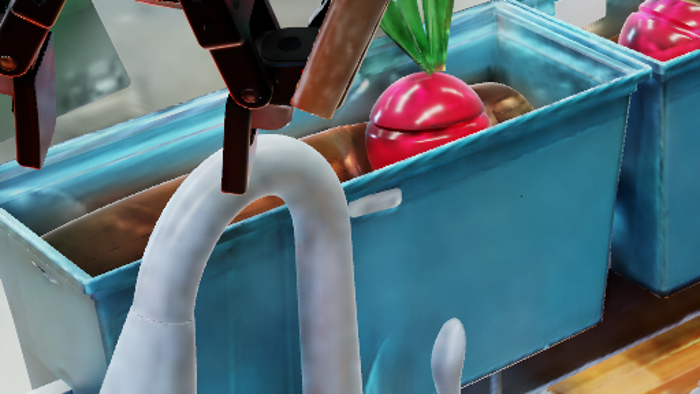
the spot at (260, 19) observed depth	54.4 cm.
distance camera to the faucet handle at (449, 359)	73.0 cm.
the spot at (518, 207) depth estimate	77.3 cm.
